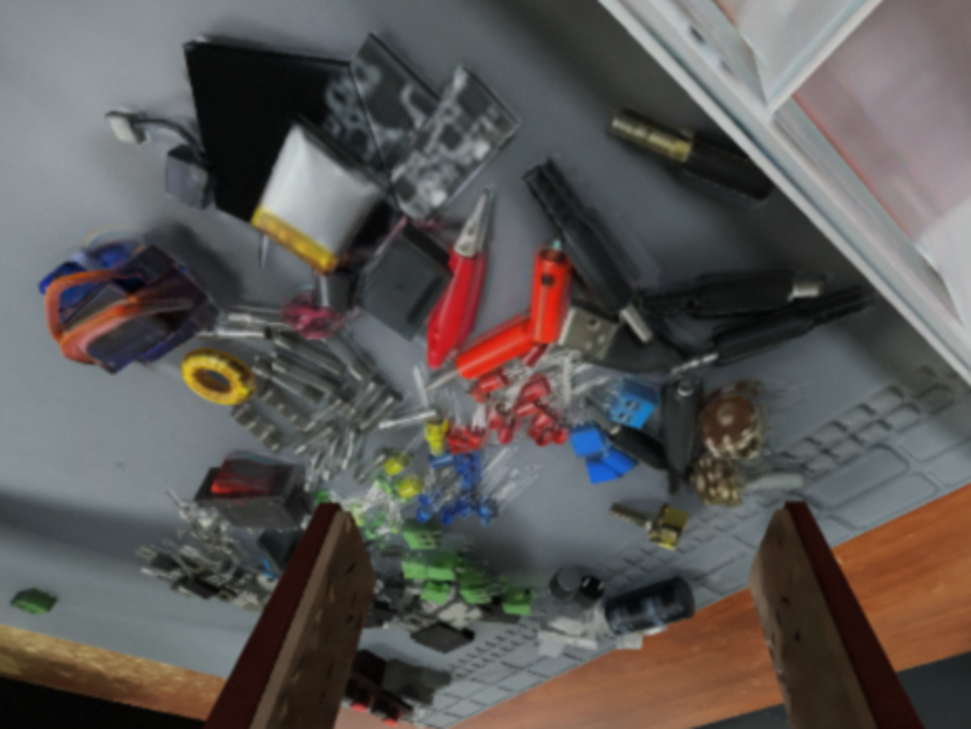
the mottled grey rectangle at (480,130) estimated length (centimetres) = 3.0
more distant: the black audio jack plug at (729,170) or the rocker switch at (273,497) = rocker switch
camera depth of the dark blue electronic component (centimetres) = 12.6
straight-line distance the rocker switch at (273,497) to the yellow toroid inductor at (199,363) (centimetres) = 5.3
